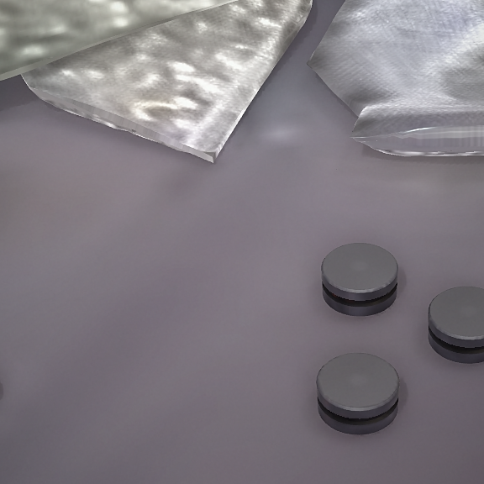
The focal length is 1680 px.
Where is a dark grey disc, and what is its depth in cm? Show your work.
Location: (344, 275)
Endpoints: (322, 279), (397, 279)
Apparent size = 397 - 322 = 75 px
True size ≈ 3.3 cm
Distance = focal length × true size / apparent size = 1680 × 3.3 / 75 = 73.9 cm
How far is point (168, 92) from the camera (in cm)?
86.9
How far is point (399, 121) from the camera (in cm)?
81.2
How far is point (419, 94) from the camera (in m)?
0.838
